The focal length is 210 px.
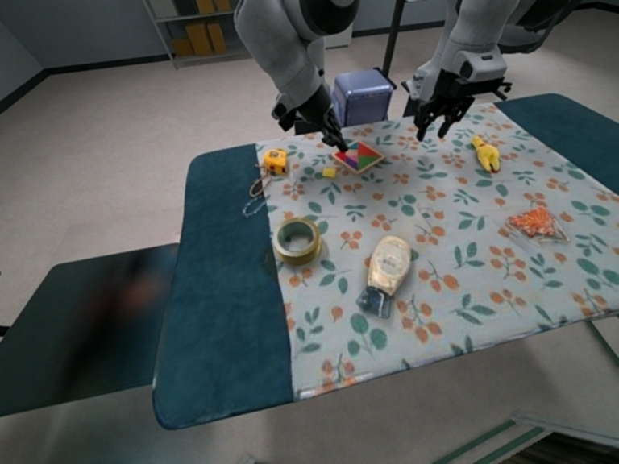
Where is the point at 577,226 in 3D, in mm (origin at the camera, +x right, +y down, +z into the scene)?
(606, -12, 473)

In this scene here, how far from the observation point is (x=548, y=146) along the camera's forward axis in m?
0.635

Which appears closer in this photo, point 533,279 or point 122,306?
point 533,279

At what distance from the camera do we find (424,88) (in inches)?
30.89

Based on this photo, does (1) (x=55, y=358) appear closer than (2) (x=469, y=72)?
No

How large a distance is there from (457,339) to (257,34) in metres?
0.621

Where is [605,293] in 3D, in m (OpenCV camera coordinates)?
(0.553, 0.115, 0.391)

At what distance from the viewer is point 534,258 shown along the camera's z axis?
1.430 feet

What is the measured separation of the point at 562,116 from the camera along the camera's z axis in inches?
28.28

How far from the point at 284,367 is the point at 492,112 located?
1038 millimetres

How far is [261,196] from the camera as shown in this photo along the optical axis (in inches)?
22.63

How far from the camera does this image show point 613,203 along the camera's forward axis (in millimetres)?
504

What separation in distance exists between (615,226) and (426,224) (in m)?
0.408

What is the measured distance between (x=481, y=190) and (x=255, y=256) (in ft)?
1.967

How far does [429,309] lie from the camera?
389mm

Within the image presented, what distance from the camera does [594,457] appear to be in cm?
53.4
